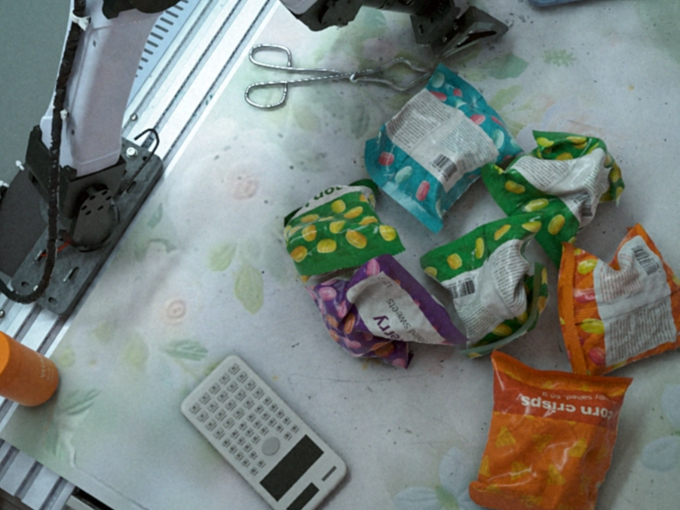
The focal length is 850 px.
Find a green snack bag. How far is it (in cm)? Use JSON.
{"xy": [497, 253], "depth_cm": 79.3}
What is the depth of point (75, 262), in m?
0.89
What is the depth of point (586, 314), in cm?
80.4
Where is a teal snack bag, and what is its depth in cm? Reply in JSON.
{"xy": [460, 142], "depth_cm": 85.4}
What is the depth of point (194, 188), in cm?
92.1
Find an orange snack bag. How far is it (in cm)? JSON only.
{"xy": [554, 485], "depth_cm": 76.0}
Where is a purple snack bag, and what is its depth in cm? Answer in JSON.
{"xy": [363, 323], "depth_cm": 79.2}
